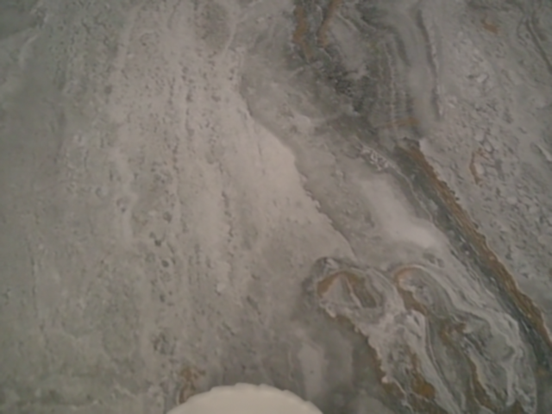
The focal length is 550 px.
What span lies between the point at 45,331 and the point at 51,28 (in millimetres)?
129

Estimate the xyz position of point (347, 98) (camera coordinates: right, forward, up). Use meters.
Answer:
(0.029, 0.223, 0.044)

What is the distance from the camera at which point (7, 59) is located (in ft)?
0.73

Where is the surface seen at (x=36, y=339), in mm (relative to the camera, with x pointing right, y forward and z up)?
(-76, 176, -42)

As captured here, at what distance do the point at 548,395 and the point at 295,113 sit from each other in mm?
133

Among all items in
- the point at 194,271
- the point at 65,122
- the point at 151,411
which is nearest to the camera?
the point at 151,411

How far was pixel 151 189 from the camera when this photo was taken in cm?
20.1

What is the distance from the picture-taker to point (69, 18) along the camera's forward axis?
234 mm

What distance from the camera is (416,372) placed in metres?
0.18

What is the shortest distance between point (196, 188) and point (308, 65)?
73 millimetres

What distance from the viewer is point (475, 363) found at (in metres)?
0.18

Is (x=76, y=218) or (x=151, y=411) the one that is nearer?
(x=151, y=411)

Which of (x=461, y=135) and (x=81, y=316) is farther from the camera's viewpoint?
(x=461, y=135)

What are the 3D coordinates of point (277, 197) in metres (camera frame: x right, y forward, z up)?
(0.000, 0.202, 0.004)

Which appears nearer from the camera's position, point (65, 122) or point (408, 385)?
point (408, 385)

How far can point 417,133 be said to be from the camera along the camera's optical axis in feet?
0.71

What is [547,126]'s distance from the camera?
22.2cm

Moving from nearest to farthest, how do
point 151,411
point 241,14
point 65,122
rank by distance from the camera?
1. point 151,411
2. point 65,122
3. point 241,14

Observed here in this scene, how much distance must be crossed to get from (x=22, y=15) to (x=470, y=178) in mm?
196

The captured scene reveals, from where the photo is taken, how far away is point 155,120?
0.21 m

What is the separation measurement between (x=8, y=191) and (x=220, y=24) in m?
0.11

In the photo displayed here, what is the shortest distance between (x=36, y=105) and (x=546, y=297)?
0.20 m

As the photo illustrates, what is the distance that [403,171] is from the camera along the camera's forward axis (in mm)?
210
